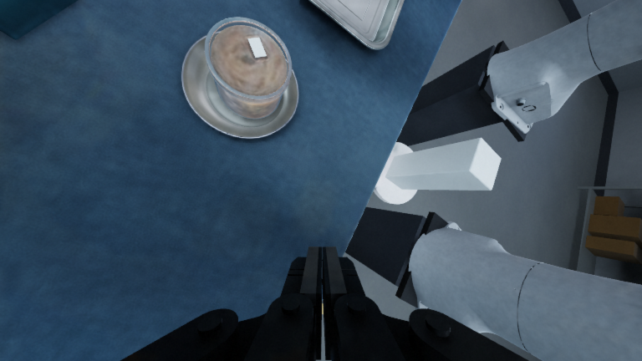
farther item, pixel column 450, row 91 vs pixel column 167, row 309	pixel column 450, row 91
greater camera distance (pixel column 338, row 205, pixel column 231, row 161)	pixel column 338, row 205
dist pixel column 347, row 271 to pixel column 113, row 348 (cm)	29
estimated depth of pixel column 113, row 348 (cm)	19
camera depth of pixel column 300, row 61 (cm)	28
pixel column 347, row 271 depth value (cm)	8
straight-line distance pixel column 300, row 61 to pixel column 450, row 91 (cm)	46
